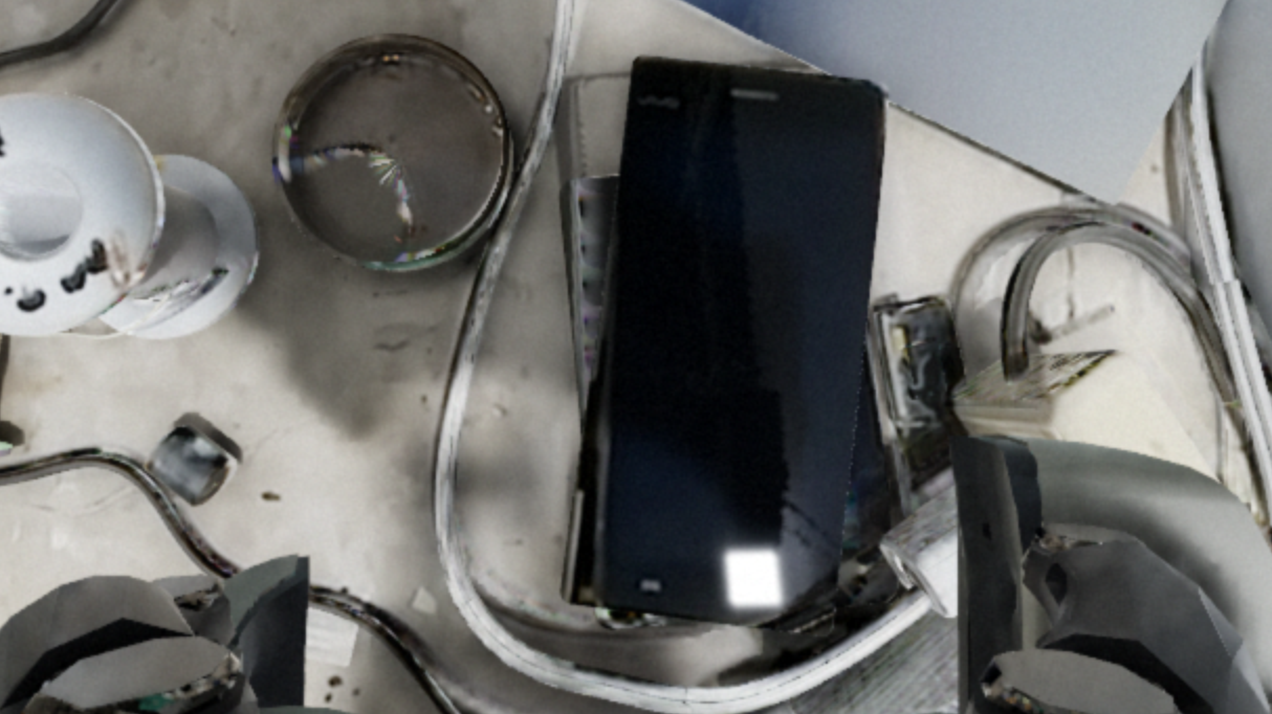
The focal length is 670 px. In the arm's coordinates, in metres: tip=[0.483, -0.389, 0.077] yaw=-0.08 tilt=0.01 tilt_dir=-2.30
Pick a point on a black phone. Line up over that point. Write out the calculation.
Black phone: at (707, 377)
Spot straight below the gripper: (630, 522)
Gap right in the picture ≈ 0.019 m
Gap up in the picture ≈ 0.036 m
Picture right, in the arm's axes = (cos(yaw), sin(yaw)) = (cos(-0.08), sin(-0.08)) = (0.997, -0.080)
Picture up, in the arm's axes = (-sin(yaw), cos(yaw)) = (0.080, 0.997)
Move = gap right × picture right + gap up × picture up = 0.019 × (0.997, -0.080) + 0.036 × (0.080, 0.997) = (0.022, 0.034) m
Goal = tip + move = (0.483, -0.389) + (0.022, 0.034) = (0.505, -0.355) m
Length of the move = √(0.022² + 0.034²) = 0.040 m
Already lined up (within 0.02 m)? 0.040 ≥ 0.02, so no
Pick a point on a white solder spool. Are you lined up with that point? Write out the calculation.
White solder spool: at (110, 210)
Spot straight below the gripper: (630, 522)
Gap right in the picture ≈ -0.109 m
Gap up in the picture ≈ 0.072 m
Picture right, in the arm's axes = (cos(yaw), sin(yaw)) = (cos(-0.08), sin(-0.08)) = (0.997, -0.080)
Picture up, in the arm's axes = (-sin(yaw), cos(yaw)) = (0.080, 0.997)
Move = gap right × picture right + gap up × picture up = -0.109 × (0.997, -0.080) + 0.072 × (0.080, 0.997) = (-0.103, 0.081) m
Goal = tip + move = (0.483, -0.389) + (-0.103, 0.081) = (0.380, -0.308) m
Length of the move = √((-0.103)² + 0.081²) = 0.131 m
Lined up (within 0.02 m)? 0.131 ≥ 0.02, so no
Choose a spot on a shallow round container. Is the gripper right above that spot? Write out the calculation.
Shallow round container: at (376, 116)
Spot straight below the gripper: (630, 522)
Gap right in the picture ≈ -0.070 m
Gap up in the picture ≈ 0.106 m
Picture right, in the arm's axes = (cos(yaw), sin(yaw)) = (cos(-0.08), sin(-0.08)) = (0.997, -0.080)
Picture up, in the arm's axes = (-sin(yaw), cos(yaw)) = (0.080, 0.997)
Move = gap right × picture right + gap up × picture up = -0.070 × (0.997, -0.080) + 0.106 × (0.080, 0.997) = (-0.061, 0.111) m
Goal = tip + move = (0.483, -0.389) + (-0.061, 0.111) = (0.422, -0.278) m
Length of the move = √((-0.061)² + 0.111²) = 0.127 m
Lined up (within 0.02 m)? 0.127 ≥ 0.02, so no
